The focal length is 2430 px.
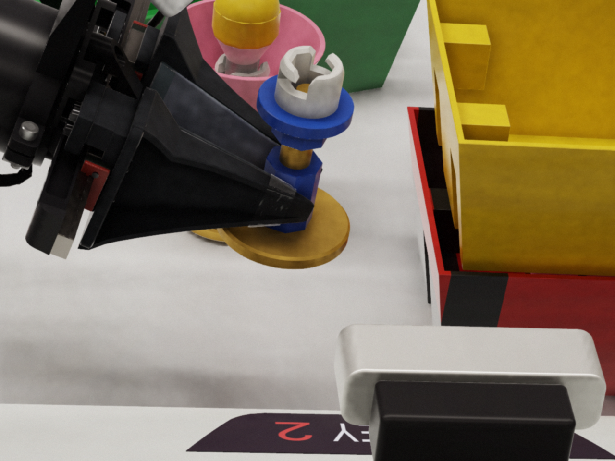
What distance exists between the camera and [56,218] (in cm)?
83.6

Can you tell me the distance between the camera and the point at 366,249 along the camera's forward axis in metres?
1.083

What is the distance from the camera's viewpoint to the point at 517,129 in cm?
104.9

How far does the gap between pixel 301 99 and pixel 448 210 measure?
139 millimetres

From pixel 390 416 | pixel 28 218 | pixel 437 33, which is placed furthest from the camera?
pixel 28 218

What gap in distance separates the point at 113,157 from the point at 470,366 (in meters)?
0.220

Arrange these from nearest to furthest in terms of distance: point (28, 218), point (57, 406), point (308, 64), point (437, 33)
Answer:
point (57, 406) → point (308, 64) → point (437, 33) → point (28, 218)

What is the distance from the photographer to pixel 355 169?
113.6 centimetres

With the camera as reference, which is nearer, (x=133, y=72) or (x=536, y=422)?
(x=536, y=422)

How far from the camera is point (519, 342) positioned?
27.83 inches

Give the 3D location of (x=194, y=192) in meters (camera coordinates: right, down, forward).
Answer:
(-0.042, -0.014, 0.910)

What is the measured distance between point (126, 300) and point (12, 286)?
4.9 centimetres

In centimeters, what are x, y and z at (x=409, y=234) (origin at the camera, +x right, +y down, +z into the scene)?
(4.6, 0.2, 109.6)

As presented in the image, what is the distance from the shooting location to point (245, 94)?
40.32 inches

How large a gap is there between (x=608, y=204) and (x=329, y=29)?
247mm

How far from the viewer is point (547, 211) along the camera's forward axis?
3.107 feet

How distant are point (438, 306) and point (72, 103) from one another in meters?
0.179

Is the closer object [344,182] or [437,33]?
[437,33]

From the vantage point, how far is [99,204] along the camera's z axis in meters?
0.881

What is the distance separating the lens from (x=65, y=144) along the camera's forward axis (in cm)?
87.4

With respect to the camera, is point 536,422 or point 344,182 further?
point 344,182

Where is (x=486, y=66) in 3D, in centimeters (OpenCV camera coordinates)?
(7.4, -6.7, 100.0)

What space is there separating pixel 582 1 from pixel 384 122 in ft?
0.563
